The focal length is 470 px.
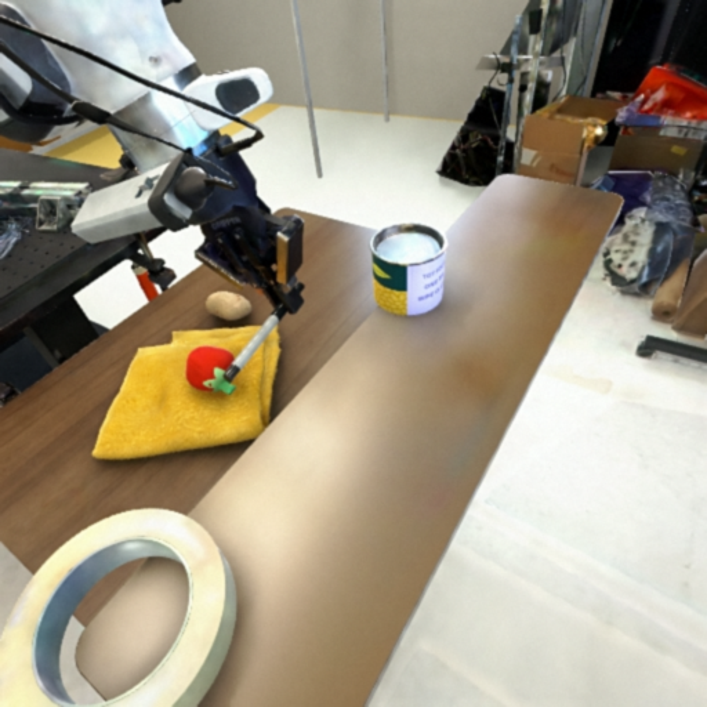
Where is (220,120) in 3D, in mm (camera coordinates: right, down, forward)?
(-104, -181, 368)

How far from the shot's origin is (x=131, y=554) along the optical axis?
0.915 feet

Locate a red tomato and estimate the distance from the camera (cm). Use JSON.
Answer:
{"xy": [209, 379], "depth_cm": 49.0}

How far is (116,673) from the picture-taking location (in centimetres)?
24.3

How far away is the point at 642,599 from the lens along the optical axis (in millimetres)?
985

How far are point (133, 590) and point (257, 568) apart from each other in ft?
0.236

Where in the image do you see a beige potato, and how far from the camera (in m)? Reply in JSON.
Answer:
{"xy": [232, 304], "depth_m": 0.619}

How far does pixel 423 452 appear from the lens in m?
0.321

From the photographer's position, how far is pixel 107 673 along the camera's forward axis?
0.243m

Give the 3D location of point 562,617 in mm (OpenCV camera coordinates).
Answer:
(433, 547, 976)

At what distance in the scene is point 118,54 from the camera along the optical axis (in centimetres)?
32.6

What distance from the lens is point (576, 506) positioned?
113.8 cm

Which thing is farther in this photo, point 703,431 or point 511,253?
point 703,431

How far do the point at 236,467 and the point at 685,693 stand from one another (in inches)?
40.94

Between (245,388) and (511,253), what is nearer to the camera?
(511,253)

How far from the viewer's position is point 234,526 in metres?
0.294

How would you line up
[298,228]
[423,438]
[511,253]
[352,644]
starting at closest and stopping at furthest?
[352,644]
[423,438]
[298,228]
[511,253]

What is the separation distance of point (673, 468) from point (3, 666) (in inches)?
53.83

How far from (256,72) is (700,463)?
1.347m
